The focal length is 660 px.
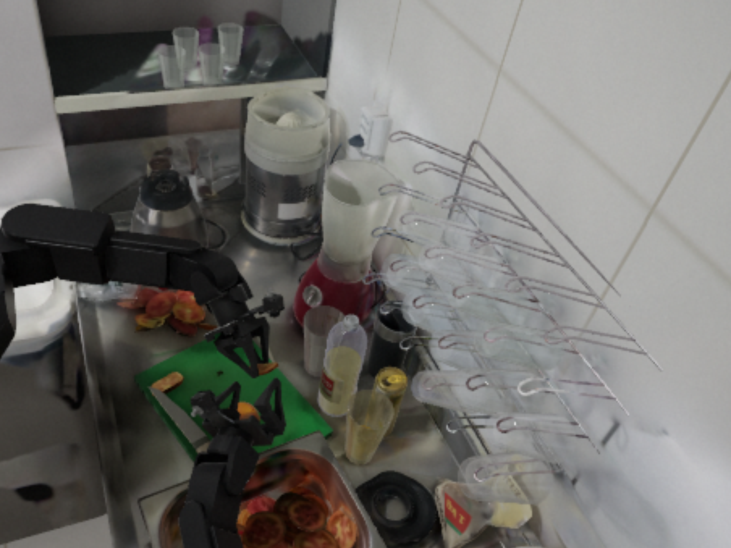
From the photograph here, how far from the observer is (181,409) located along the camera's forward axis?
122.9 centimetres

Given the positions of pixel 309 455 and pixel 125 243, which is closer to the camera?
pixel 125 243

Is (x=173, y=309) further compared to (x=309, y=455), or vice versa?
(x=173, y=309)

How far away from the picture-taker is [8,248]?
1.012 m

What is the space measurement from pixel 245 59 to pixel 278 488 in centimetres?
104.9

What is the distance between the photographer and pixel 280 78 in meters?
1.590

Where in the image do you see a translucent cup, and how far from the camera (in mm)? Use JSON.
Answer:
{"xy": [372, 413], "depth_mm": 1218}

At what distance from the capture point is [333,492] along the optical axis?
113.7 cm

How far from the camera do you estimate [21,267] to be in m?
1.040

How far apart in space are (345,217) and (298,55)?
2.189ft

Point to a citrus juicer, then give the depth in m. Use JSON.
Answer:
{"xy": [259, 146], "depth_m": 1.458}

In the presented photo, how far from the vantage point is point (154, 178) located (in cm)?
145.3

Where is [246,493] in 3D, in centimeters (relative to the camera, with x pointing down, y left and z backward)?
(38.5, 20.9, -114.1)

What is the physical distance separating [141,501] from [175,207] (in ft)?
2.152

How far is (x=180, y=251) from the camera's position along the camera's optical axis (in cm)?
106.6

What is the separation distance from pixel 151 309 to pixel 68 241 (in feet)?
1.363

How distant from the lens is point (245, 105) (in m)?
1.623

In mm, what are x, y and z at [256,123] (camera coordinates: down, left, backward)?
(-332, 242, -1435)

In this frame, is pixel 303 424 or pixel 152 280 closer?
pixel 152 280
